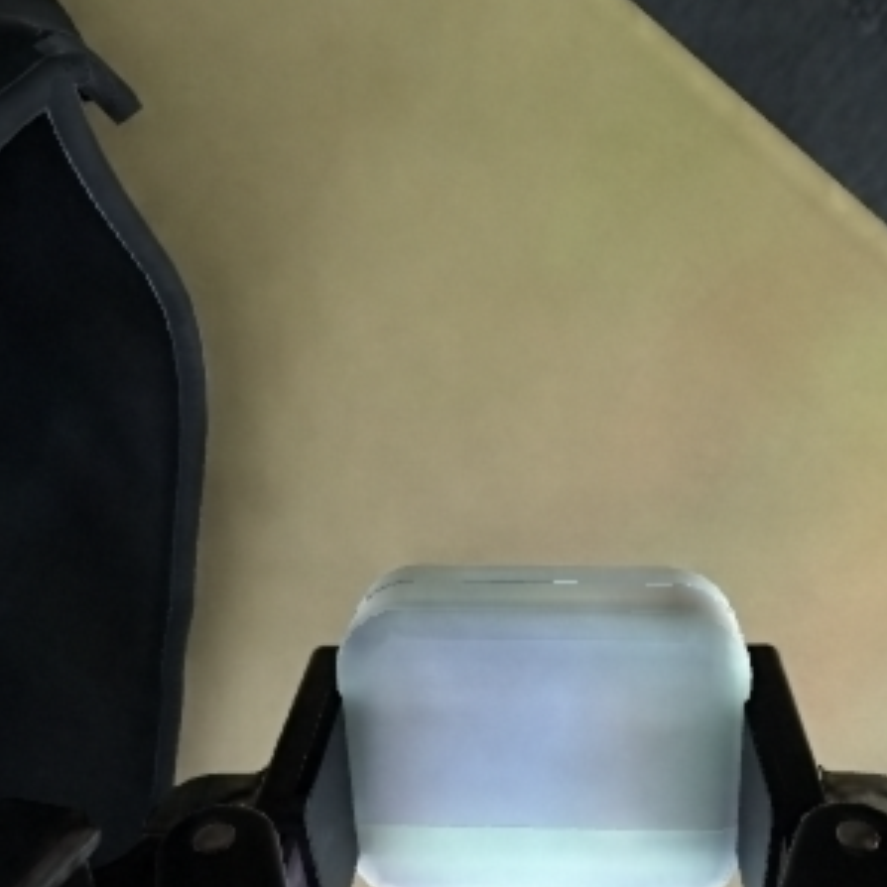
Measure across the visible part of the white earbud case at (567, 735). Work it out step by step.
True size ~ 5.0 cm
Endpoints: (345, 732), (740, 738)
Apparent size = sqrt((740 - 345)**2 + (738 - 732)**2) = 395 px
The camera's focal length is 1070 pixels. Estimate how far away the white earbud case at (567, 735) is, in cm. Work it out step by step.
Distance = focal length * true size / apparent size = 1070 * 5.0 / 395 = 13.5 cm
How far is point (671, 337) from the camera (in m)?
0.167
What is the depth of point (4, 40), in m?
0.109
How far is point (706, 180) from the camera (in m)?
0.158
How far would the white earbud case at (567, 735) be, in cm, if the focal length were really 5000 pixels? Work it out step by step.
Distance = focal length * true size / apparent size = 5000 * 5.0 / 395 = 63.3 cm
